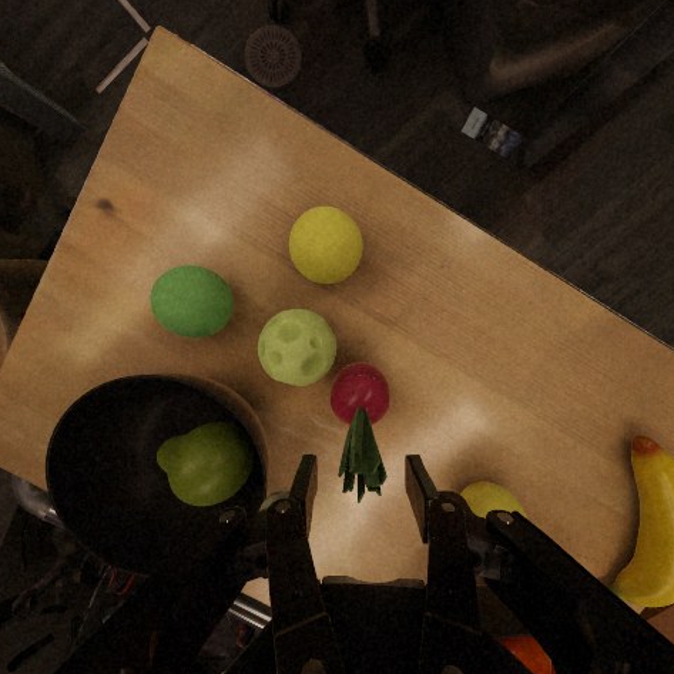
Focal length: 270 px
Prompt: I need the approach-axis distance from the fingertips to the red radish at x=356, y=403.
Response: About 0.054 m along the axis.

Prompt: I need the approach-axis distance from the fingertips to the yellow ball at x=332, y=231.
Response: About 0.055 m along the axis.

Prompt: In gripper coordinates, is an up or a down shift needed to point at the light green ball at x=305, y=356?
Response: In the gripper frame, pointing straight at the light green ball at x=305, y=356 requires the gripper to move up.

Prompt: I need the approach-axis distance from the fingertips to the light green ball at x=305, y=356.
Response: About 0.051 m along the axis.

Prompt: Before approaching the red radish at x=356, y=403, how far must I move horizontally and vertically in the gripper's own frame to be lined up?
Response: It's 0.001 m left and 0.016 m up in the gripper's frame.

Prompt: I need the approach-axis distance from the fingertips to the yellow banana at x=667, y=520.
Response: About 0.083 m along the axis.

